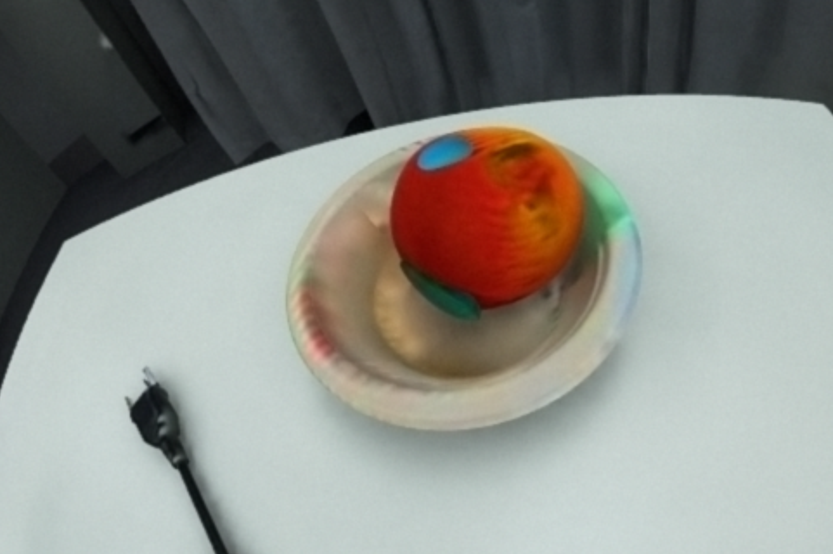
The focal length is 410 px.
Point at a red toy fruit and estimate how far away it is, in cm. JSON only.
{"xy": [499, 232], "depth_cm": 13.5}
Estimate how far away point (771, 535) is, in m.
0.10
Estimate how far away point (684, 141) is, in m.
0.21
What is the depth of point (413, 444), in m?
0.17
